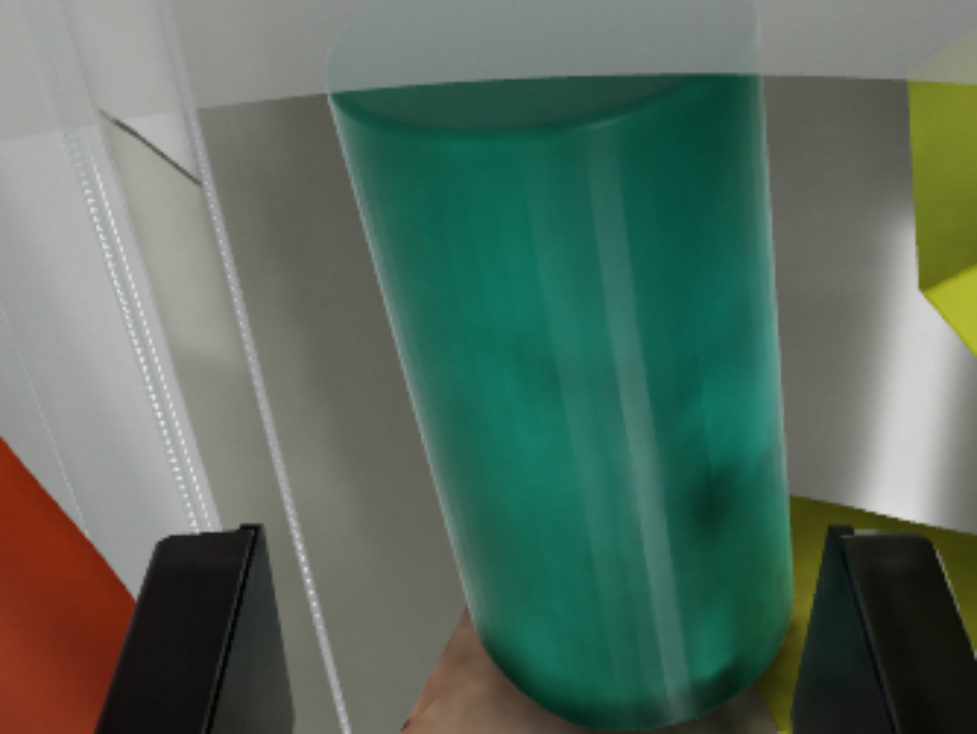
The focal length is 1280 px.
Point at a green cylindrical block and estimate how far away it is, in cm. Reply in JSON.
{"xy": [519, 296], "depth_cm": 8.3}
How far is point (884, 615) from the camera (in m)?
0.07
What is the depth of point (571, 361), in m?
0.09
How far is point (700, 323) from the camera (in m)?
0.09
